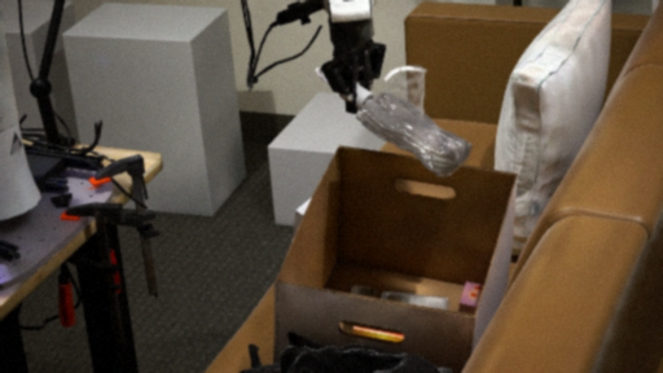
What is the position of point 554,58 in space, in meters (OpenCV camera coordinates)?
(0.419, -0.239, 2.771)

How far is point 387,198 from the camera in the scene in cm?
259.6

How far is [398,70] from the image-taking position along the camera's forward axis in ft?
8.017

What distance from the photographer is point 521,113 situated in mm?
2690

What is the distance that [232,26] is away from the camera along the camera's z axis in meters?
4.366

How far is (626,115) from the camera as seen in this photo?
238.6cm

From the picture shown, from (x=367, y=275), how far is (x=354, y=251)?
0.160 feet

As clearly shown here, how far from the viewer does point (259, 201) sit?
413.8 cm

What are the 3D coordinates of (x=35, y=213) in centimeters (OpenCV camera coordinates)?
(-48.6, 4.4, 242.7)

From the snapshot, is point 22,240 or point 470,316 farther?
point 22,240

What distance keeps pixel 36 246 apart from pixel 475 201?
75.1 cm

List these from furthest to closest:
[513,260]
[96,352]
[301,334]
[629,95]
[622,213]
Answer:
[513,260]
[96,352]
[629,95]
[301,334]
[622,213]

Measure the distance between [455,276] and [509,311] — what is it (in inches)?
30.45

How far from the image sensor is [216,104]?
4044 millimetres

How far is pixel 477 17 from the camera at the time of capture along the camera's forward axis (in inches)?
131.41

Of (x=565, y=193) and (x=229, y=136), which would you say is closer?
(x=565, y=193)

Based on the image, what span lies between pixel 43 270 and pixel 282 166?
65.58 inches
